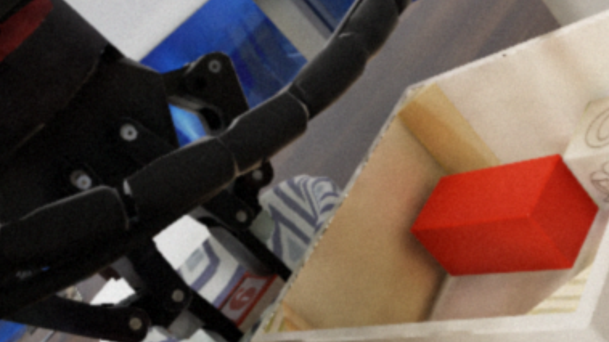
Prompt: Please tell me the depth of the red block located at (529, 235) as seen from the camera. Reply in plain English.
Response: The red block located at (529, 235) has a depth from the camera of 275 mm.

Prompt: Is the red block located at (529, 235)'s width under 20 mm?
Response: no

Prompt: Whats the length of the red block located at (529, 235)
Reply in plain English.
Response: The estimate for the length of the red block located at (529, 235) is 68 mm.

